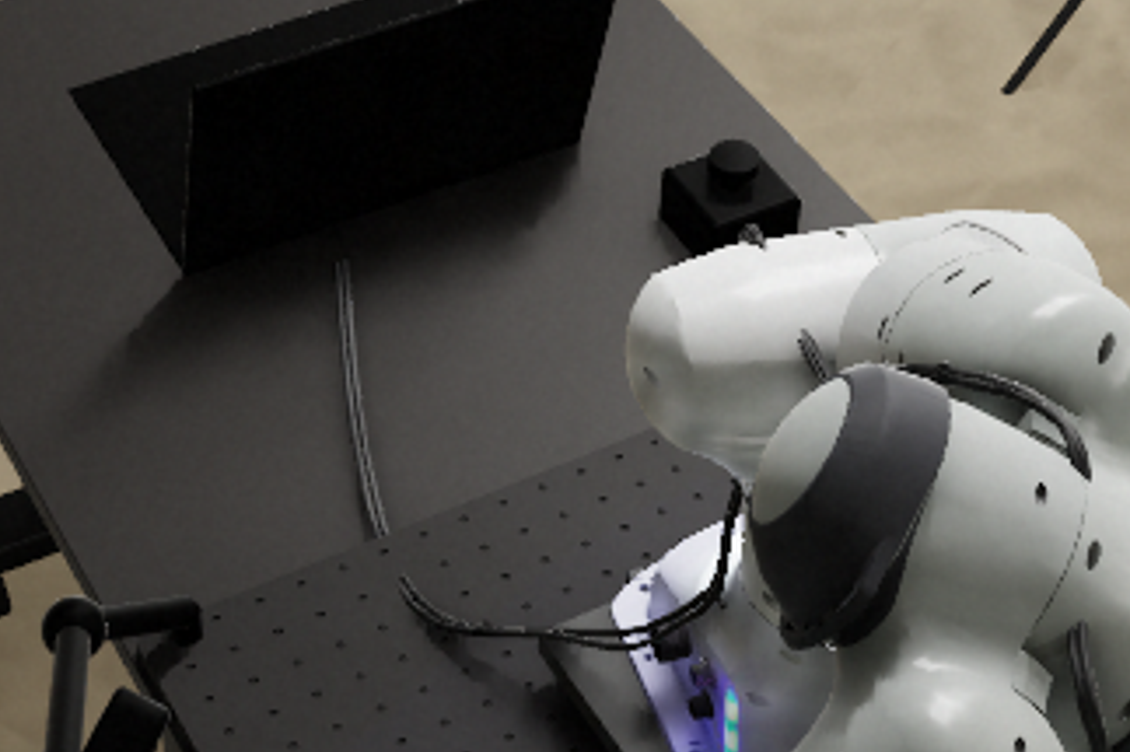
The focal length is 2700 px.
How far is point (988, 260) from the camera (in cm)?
120.5
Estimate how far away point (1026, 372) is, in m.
1.128
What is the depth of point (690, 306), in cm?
136.9
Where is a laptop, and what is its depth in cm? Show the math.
Pixel: (341, 138)
Endpoints: (126, 183), (608, 22)
Size in the image = sqrt((608 - 126)^2 + (183 - 22)^2) = 508 px
Actual size: about 39.9 cm
Distance = focal length * actual size / size in the image = 2700 * 39.9 / 508 = 212.1 cm
